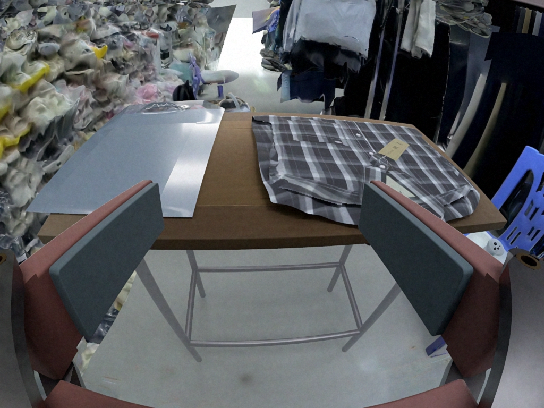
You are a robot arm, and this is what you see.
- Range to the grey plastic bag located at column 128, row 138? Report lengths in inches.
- Roughly 18.7in.
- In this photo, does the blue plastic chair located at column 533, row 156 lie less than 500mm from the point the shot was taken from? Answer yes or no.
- No.
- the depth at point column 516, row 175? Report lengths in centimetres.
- Approximately 71.9cm.
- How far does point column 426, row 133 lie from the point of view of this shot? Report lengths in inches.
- Roughly 49.7in.
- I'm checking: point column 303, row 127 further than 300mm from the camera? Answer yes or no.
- Yes.
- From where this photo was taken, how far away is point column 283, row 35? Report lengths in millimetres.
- It's 985mm away.
